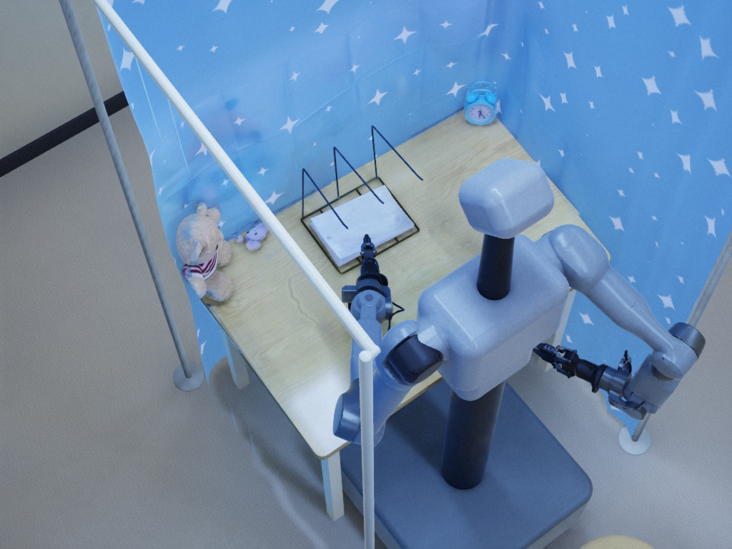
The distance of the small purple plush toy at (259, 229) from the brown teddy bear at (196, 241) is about 0.34 m.
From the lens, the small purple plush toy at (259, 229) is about 3.41 m away.
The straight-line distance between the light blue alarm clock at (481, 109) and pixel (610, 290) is 1.00 m.
